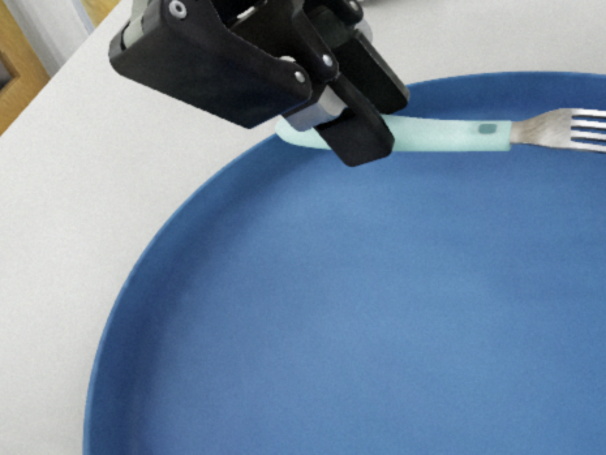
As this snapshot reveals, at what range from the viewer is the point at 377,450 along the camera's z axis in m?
0.184

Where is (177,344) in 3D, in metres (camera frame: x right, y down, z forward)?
(-0.048, 0.045, 0.225)

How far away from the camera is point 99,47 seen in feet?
1.444

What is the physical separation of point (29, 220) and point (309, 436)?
0.204 metres

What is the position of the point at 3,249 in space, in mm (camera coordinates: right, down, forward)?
(-160, 12, 298)

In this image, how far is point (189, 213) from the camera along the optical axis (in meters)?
0.250

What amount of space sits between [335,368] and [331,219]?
68 millimetres

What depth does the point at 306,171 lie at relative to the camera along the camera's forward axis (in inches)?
10.74

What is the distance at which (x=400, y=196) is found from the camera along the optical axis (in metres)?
0.250

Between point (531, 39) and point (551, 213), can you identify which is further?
point (531, 39)

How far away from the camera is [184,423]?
0.203 m

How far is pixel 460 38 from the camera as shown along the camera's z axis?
0.322 meters

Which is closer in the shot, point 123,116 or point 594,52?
point 594,52

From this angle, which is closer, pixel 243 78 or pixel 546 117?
pixel 243 78

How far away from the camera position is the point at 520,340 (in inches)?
7.77

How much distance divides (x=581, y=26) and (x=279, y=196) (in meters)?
0.175

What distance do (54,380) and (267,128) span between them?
16.1cm
